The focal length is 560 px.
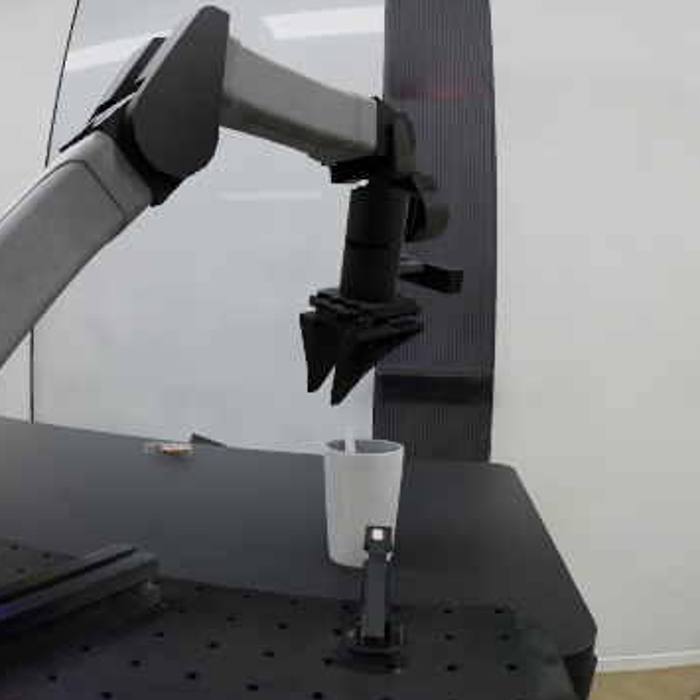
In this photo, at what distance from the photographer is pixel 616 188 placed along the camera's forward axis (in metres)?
1.347

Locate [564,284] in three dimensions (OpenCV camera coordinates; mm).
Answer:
(561, -166, 1386)

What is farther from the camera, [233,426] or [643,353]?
[233,426]

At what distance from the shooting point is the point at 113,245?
1647mm

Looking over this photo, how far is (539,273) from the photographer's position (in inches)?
55.06

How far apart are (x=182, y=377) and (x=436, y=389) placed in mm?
736

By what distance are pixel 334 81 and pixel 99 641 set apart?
1552 millimetres

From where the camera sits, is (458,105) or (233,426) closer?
(458,105)

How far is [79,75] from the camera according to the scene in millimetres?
1673

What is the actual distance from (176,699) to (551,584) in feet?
1.367

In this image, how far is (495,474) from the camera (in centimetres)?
96.6

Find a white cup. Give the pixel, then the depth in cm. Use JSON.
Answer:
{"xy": [369, 497], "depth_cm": 55.8}

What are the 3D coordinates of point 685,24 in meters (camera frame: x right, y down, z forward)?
(1.005, -0.963, 1.271)

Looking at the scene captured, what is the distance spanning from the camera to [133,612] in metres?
0.274

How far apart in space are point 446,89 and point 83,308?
1300 mm

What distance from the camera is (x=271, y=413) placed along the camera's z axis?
5.103 feet

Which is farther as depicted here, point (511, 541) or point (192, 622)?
point (511, 541)

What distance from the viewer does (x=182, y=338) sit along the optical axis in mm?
1604
